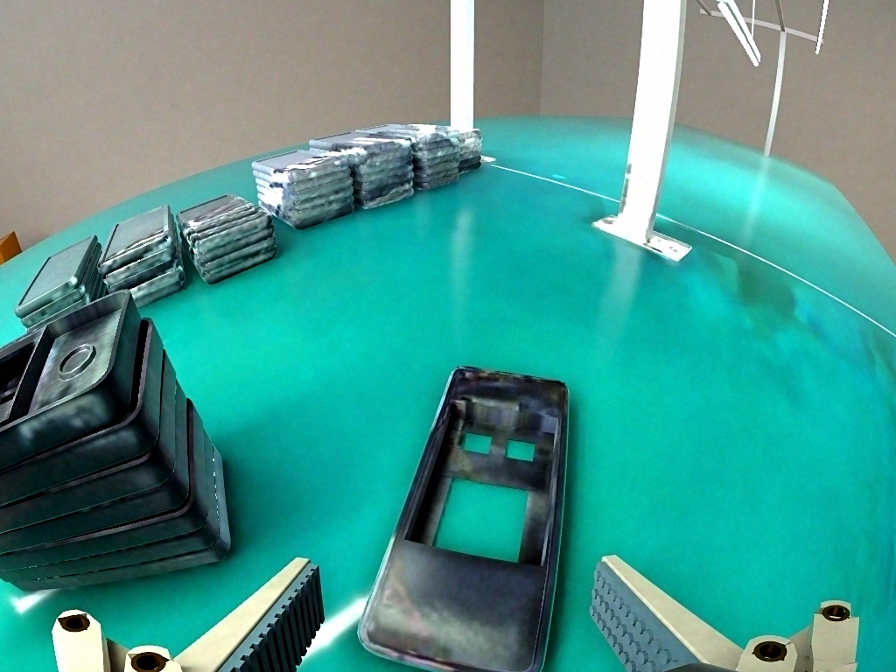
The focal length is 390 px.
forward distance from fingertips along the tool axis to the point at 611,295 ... 14 centimeters.
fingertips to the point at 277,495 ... 8 centimeters.
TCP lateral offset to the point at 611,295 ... Right: 11 centimeters.
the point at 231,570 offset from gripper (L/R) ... Left: 8 centimeters.
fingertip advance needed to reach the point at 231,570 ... 1 centimeter.
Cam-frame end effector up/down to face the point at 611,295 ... Up.
